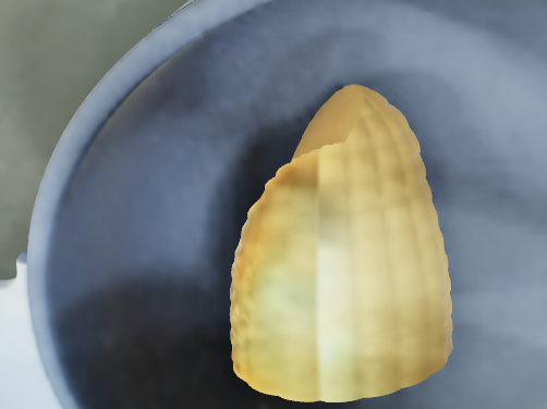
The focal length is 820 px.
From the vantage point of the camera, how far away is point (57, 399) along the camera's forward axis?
128mm

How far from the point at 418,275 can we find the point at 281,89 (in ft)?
0.14

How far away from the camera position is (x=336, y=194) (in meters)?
0.12

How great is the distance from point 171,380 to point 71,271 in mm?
38

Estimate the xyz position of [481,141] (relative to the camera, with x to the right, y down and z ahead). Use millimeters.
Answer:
(37, -11, 145)

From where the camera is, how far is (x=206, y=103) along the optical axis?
14.2 centimetres

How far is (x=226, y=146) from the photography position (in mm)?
150

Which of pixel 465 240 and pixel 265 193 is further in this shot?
pixel 465 240

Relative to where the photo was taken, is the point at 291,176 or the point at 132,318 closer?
the point at 291,176

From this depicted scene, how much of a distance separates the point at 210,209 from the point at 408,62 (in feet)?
0.15

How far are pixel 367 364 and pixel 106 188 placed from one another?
49 millimetres

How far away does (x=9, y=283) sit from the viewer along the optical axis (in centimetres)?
11.9

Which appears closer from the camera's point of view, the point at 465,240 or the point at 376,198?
the point at 376,198

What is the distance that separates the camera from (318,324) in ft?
0.41

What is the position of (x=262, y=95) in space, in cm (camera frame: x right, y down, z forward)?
(-0.2, -1.9, 14.5)

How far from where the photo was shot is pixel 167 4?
14.8 centimetres

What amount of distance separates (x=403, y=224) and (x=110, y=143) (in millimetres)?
46

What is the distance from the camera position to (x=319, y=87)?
145 mm

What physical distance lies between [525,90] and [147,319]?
0.257 feet

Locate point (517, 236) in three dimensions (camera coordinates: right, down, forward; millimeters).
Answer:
(46, 6, 153)

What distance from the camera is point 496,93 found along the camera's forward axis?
0.458 ft
